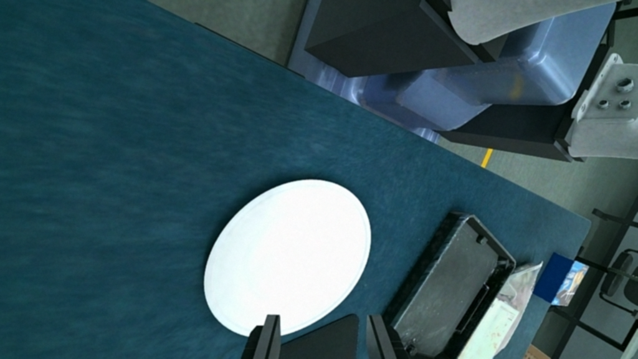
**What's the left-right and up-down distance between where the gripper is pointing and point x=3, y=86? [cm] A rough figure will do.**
21 to the left; 14 up

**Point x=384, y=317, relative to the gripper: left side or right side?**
right

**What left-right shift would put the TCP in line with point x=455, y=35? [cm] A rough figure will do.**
18 to the right

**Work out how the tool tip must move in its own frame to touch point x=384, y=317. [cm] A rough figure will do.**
11 to the right; 20 down; 26 forward

